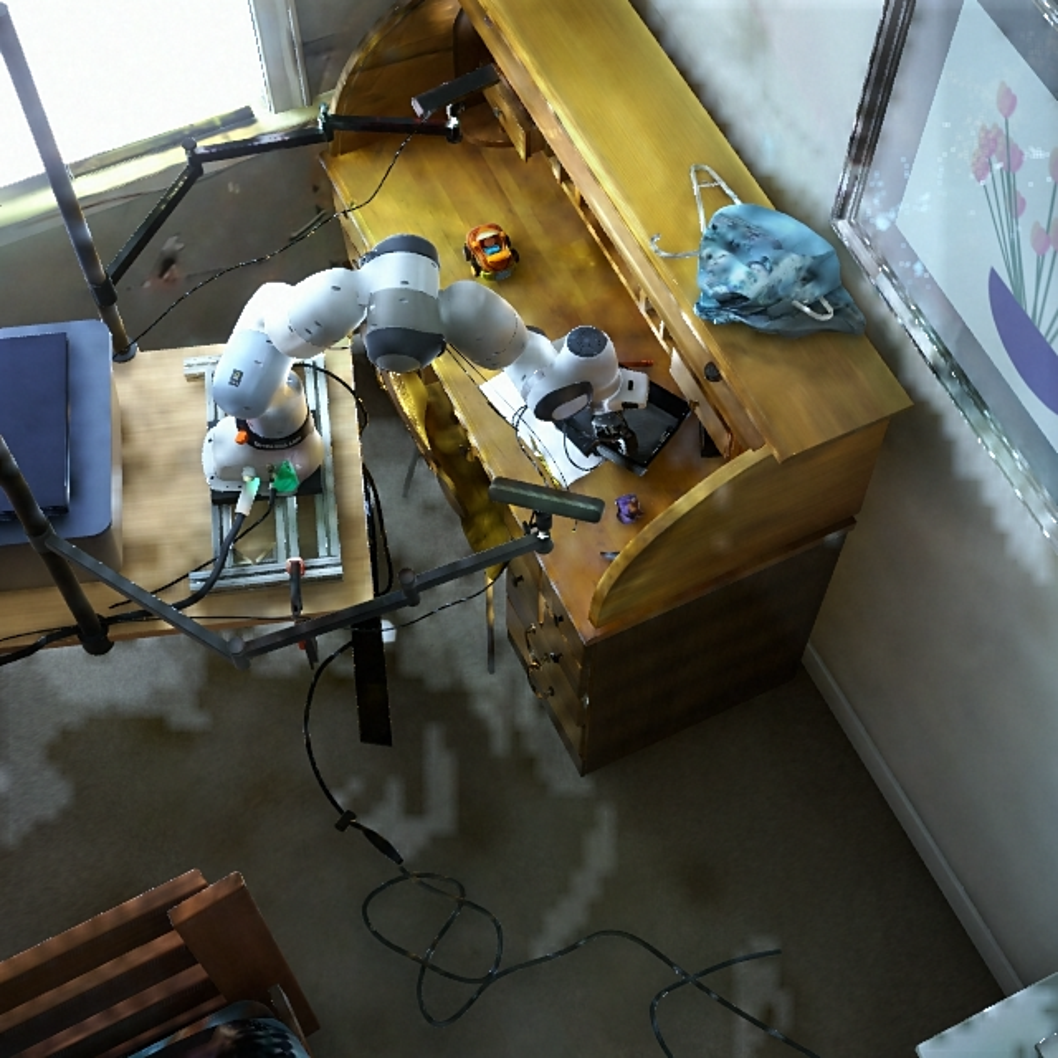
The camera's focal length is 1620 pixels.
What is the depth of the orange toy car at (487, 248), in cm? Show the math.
Physical size ≈ 12.0 cm
Opposite edges: (476, 226), (502, 278)
Size in pixels = √((502 − 476)² + (278 − 226)²) = 58 px
Distance = focal length × physical size ÷ size in pixels = 1620 × 12.0 ÷ 58 = 335.2 cm
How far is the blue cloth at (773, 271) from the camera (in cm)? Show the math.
Physical size ≈ 24.5 cm
Opposite edges: (699, 256), (842, 286)
Size in pixels = √((842 − 699)² + (286 − 256)²) = 146 px
Distance = focal length × physical size ÷ size in pixels = 1620 × 24.5 ÷ 146 = 271.8 cm
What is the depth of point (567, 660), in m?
3.142
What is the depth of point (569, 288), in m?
3.255
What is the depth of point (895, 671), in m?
3.246
